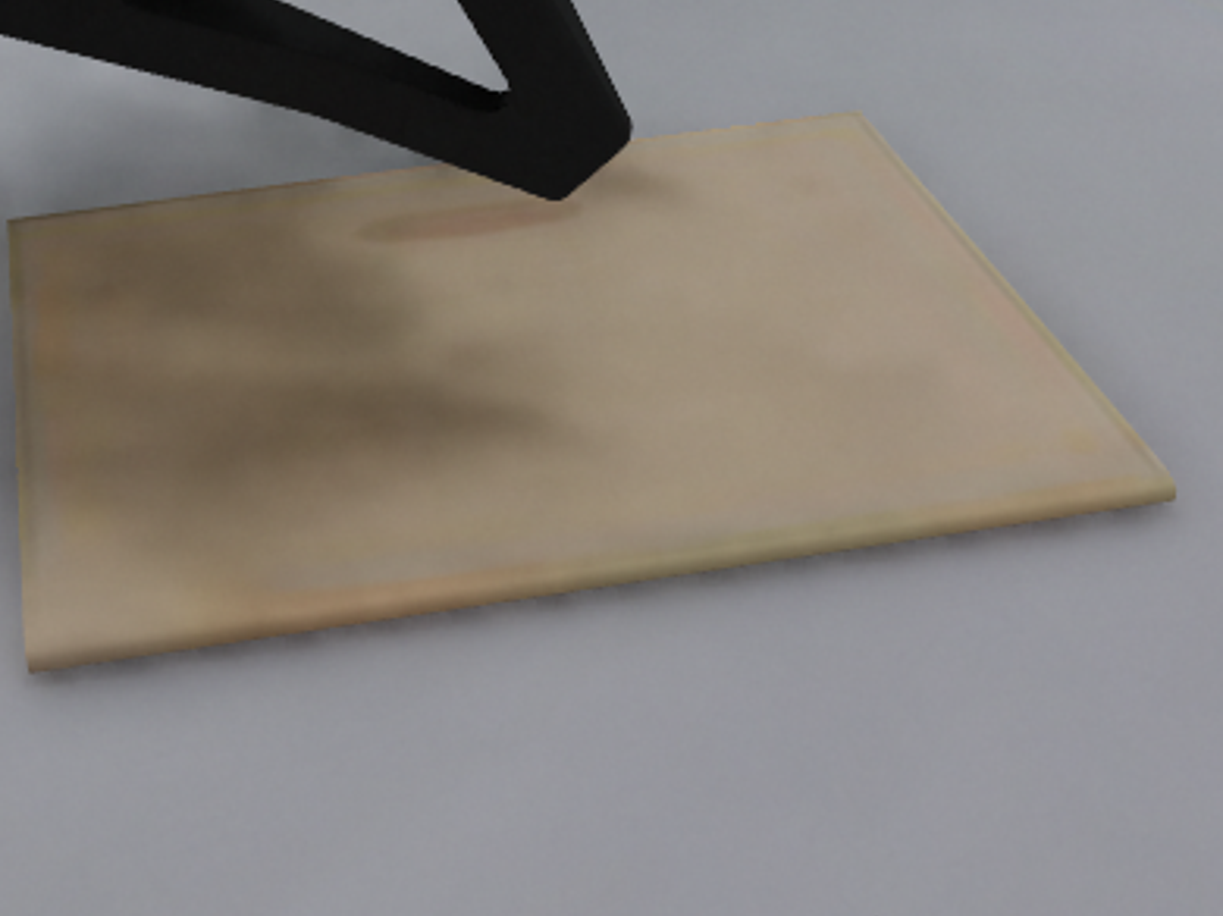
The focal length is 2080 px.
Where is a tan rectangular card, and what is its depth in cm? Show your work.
Pixel: (497, 378)
Endpoints: (16, 446), (1018, 296)
Size in pixels = √((1018 - 16)² + (446 - 296)²) = 1013 px
Real size ≈ 14.1 cm
Depth = focal length × real size / size in pixels = 2080 × 14.1 / 1013 = 29.0 cm
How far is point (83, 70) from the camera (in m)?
0.379
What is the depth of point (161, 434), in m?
0.277
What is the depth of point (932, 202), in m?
0.319
